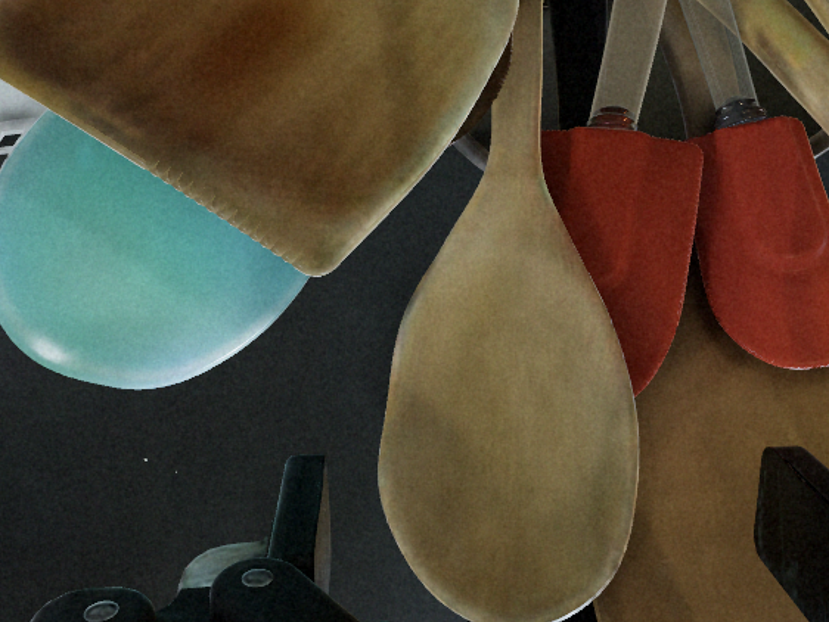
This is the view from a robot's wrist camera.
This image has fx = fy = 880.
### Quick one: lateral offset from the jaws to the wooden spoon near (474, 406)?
I'd say 0.007 m to the left.

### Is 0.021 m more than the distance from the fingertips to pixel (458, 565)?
No.

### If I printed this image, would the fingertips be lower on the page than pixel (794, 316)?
Yes.

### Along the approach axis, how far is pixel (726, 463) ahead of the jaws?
I'd say 0.045 m.

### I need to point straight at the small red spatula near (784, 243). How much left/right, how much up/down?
It needs 0.073 m to the right and 0.032 m up.

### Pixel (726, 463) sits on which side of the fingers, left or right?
Right, I think.

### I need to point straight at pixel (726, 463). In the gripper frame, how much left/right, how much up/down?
The in-plane displacement from the gripper axis to pixel (726, 463) amounts to 0.056 m to the right and 0.019 m down.

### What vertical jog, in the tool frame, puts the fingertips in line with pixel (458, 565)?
The gripper's vertical error to pixel (458, 565), expressed in its own frame, is 0.029 m down.

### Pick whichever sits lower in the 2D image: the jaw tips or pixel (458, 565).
Pixel (458, 565) is lower in the 2D image.

